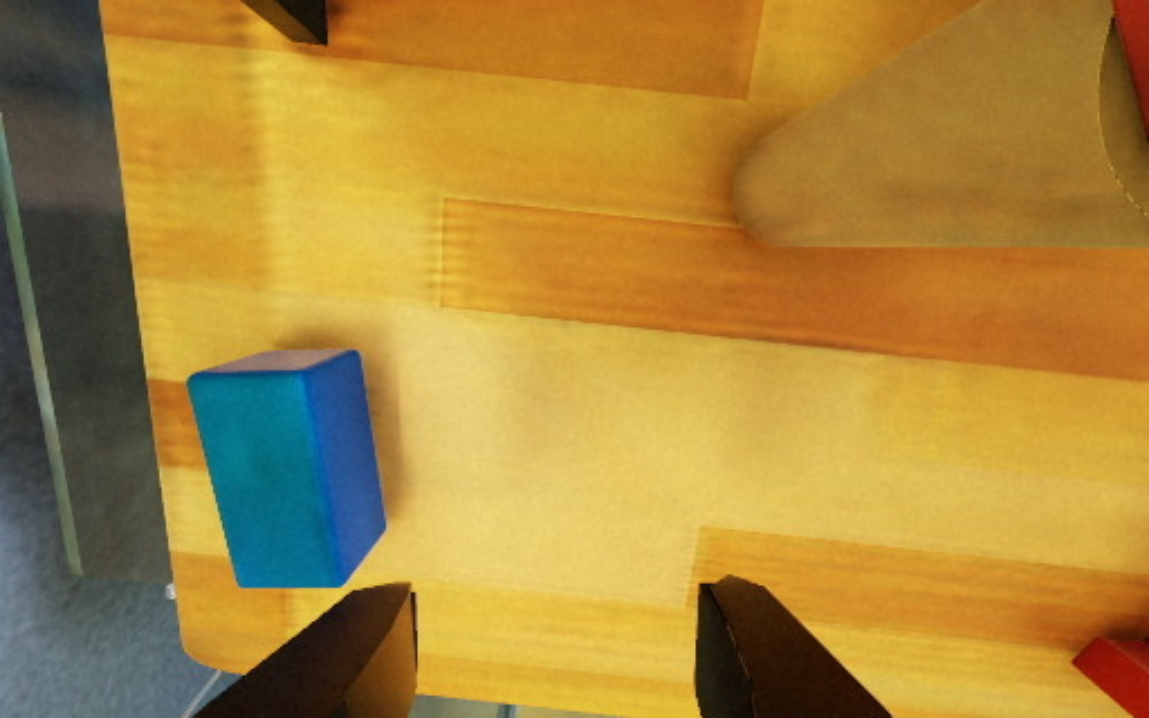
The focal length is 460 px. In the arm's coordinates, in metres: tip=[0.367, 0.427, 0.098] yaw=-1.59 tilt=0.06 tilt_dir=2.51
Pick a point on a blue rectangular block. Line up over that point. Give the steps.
Blue rectangular block: at (304, 440)
Where the gripper would land: (568, 480)
Offset right in the image: about -0.061 m
Offset up in the image: about 0.025 m
Image right, in the arm's axes = (cos(yaw), sin(yaw)) = (cos(-1.59), sin(-1.59)) = (-0.019, -1.000)
Image up, in the arm's axes = (-sin(yaw), cos(yaw)) = (1.000, -0.019)
Move = offset right * image right + offset up * image up = -0.061 * (-0.019, -1.000) + 0.025 * (1.000, -0.019) = (0.026, 0.061) m
Goal = tip + move = (0.367, 0.427) + (0.026, 0.061) = (0.393, 0.488) m
Distance to move = sqrt(0.026^2 + 0.061^2) = 0.066 m
Lined up before moving (within 0.02 m)? 0.066 >= 0.02, so no
